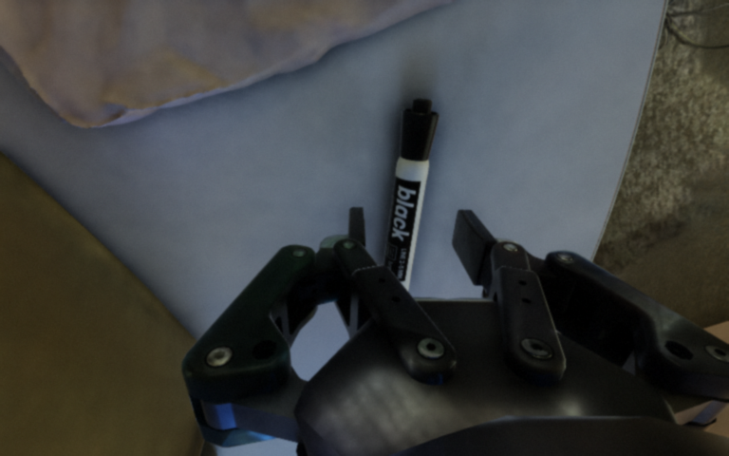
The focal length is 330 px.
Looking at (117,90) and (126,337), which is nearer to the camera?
(117,90)

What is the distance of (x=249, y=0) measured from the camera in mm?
131

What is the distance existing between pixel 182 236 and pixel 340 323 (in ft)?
0.388

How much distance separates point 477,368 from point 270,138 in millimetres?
149

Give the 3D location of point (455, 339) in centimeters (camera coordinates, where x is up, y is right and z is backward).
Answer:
(-2.9, 2.4, -8.6)

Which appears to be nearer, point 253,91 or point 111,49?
point 111,49

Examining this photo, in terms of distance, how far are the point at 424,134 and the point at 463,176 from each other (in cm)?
4.5

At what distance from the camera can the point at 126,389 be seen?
0.549 ft

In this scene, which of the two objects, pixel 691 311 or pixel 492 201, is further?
pixel 691 311

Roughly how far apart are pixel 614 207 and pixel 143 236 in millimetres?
1243

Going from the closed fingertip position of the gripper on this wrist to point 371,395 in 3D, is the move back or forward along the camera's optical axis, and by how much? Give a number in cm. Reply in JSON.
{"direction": "back", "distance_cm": 10.3}

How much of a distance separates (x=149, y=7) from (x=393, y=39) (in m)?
0.103

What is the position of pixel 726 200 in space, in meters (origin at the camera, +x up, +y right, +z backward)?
(0.087, 1.161, -1.046)

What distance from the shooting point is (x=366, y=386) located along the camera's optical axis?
0.071m

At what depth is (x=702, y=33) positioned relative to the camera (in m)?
0.825

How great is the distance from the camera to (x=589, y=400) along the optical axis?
71 millimetres

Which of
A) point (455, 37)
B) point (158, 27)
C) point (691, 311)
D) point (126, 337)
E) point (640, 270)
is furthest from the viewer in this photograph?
point (691, 311)

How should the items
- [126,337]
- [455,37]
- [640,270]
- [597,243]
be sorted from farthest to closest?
[640,270] → [597,243] → [126,337] → [455,37]

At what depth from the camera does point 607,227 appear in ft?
3.475

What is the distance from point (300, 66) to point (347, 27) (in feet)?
0.095

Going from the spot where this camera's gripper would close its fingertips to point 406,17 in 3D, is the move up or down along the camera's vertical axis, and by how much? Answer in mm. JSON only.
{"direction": "up", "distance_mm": 96}

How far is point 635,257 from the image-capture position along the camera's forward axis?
1121 millimetres

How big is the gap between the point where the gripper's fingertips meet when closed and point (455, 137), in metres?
0.056

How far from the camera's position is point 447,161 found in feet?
0.614

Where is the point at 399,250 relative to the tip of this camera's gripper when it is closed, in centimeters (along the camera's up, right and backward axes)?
(-1.5, -0.3, -1.8)

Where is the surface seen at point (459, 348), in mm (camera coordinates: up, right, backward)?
(-30, 24, -83)

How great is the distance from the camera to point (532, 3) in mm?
156
